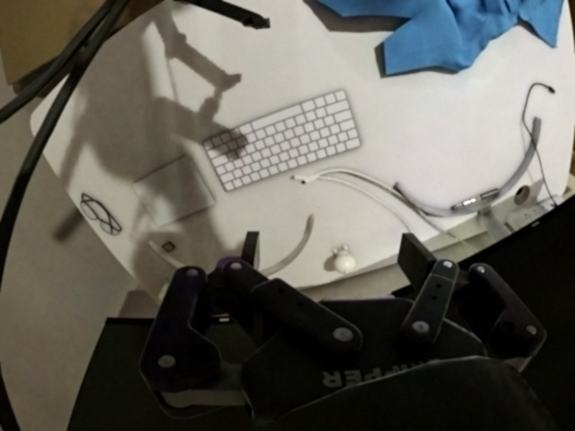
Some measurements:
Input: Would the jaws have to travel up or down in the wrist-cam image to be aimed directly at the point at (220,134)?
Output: up
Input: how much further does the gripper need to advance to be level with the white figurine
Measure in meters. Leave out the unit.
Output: 0.36
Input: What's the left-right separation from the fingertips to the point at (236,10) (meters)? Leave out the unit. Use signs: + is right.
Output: -0.08
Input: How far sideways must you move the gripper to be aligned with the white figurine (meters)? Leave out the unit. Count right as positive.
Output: +0.09
